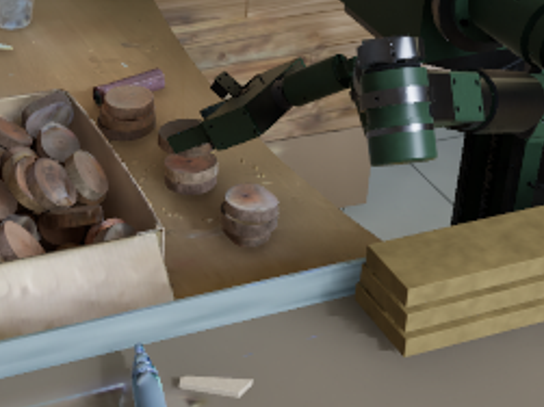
Q1. Is the wooden disc near [133, 107] out past 1 metre from the camera? (Y/N)
A1. Y.

Q2. Is the spot at [9, 382] out past 0.6 metres from the camera? (Y/N)
A2. Y.

Q3. Is the spot at [536, 221] out past 0.6 metres from the camera? (Y/N)
A3. Y.

Q4. Is the spot at [484, 291] out past 0.7 metres from the camera? (Y/N)
A4. Y.

Q5. Is the spot at [217, 172] out past 1.1 metres from the camera? (Y/N)
A5. Y.

Q6. Is the spot at [330, 156] out past 7 metres from the camera? (Y/N)
A6. N.

Q7. how far is it the spot at [536, 221] to the wooden disc near [133, 107]
(in metres) Answer in a sentence.
A7. The estimated distance from the wooden disc near [133, 107] to the spot at [536, 221] is 0.66 metres.

